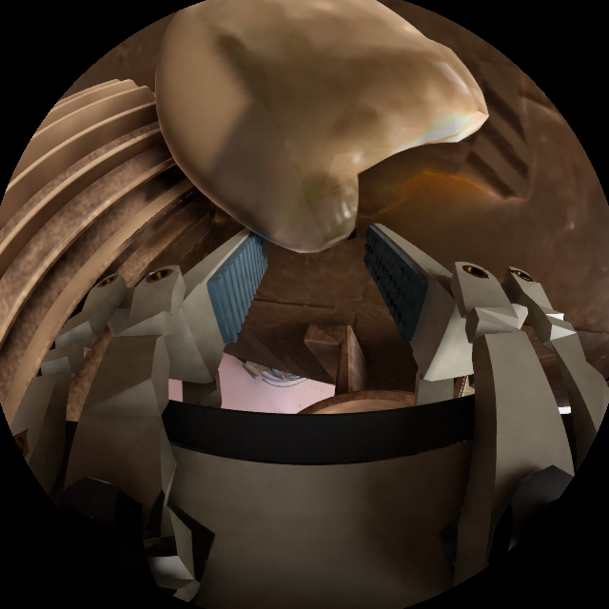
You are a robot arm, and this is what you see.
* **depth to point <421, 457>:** 1.4 centimeters
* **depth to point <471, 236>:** 8.0 centimeters
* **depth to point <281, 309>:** 19.4 centimeters
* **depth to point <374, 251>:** 8.3 centimeters
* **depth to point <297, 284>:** 15.8 centimeters
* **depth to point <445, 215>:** 7.9 centimeters
